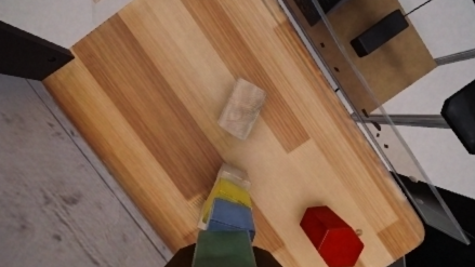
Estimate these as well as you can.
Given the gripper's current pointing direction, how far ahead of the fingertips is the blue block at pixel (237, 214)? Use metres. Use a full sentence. Along where the gripper points, the separation between its tips and the blue block at pixel (237, 214) is 0.017 metres.
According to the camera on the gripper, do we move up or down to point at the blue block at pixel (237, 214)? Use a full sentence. The gripper, to aim squarely at the blue block at pixel (237, 214), must move in the image up.
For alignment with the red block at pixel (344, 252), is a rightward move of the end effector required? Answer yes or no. yes
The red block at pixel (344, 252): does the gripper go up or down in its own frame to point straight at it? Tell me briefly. It's down in the gripper's frame.
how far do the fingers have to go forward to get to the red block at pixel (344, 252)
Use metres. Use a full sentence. Measured along the approach axis, the fingertips are short of the red block at pixel (344, 252) by 0.064 metres.
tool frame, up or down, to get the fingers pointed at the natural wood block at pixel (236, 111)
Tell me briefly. It's up.
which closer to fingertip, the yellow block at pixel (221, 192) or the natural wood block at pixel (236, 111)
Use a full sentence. Of the yellow block at pixel (221, 192) and the natural wood block at pixel (236, 111), the one closer to the gripper's fingertips is the yellow block.
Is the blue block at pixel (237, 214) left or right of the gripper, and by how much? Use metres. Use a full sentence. Lining my fingers up with the blue block at pixel (237, 214) takes a sideways move of 0.009 metres right.
